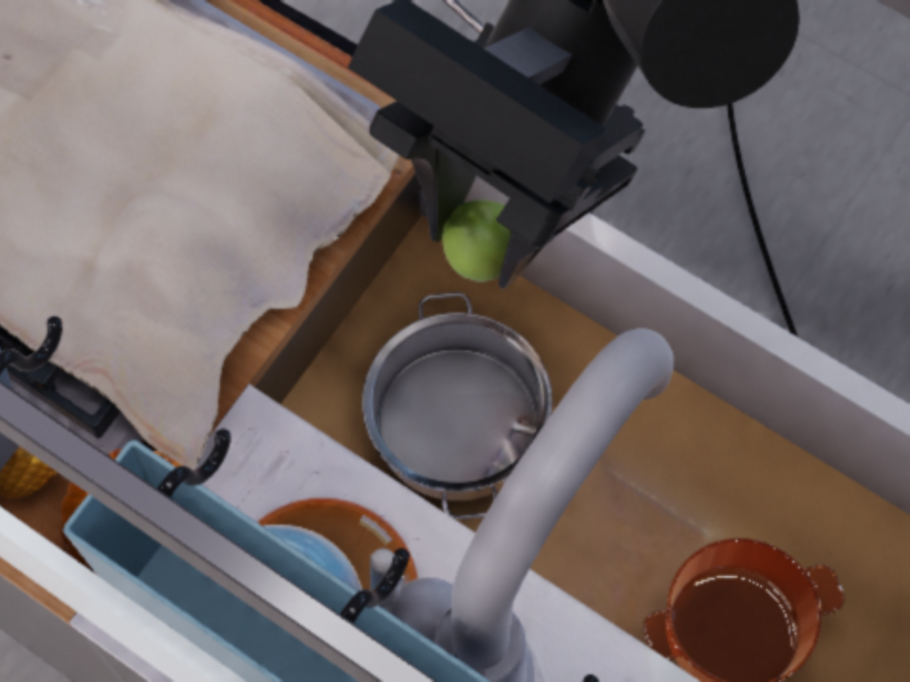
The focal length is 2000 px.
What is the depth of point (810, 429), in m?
0.980
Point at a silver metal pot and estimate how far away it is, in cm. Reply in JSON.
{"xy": [480, 387], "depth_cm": 102.9}
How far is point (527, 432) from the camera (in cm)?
101.9
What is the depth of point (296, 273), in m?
0.936
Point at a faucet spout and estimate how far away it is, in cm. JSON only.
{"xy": [518, 525], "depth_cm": 70.0}
